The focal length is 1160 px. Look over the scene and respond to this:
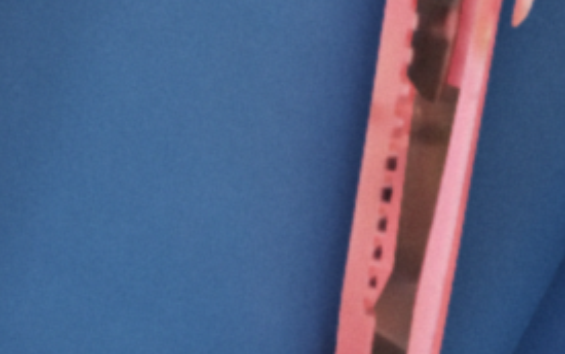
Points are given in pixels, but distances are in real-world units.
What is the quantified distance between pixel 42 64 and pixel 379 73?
0.145ft

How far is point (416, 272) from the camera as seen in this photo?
17.5cm

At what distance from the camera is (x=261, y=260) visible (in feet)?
0.578

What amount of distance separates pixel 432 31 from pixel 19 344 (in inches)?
2.81

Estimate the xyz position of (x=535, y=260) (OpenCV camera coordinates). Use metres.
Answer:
(0.045, 0.015, 0.202)

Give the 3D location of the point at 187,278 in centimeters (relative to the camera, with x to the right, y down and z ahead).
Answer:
(-1.4, 1.5, 17.2)

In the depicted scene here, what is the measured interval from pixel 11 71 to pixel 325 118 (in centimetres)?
4.5

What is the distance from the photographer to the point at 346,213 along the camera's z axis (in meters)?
0.179

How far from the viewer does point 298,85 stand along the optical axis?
0.164 metres

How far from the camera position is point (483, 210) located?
19.1cm

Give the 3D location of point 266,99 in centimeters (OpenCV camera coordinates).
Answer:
(-0.2, -1.1, 16.3)

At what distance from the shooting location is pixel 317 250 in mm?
180

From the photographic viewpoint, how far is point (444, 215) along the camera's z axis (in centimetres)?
16.8

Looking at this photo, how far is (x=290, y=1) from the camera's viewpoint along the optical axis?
157mm

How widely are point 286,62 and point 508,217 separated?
2.16 inches

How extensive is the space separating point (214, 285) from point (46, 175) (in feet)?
0.108

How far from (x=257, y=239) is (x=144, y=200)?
0.065 feet

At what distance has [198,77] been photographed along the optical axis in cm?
15.7
